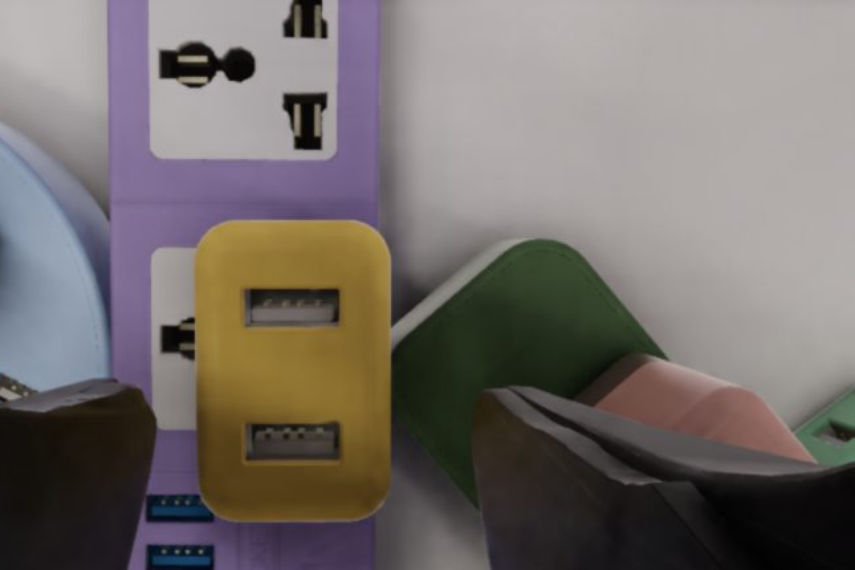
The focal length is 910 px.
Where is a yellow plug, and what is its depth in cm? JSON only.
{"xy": [316, 390], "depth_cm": 12.1}
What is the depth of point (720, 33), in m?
0.19
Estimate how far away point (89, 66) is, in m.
0.19
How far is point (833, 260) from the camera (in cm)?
19.8
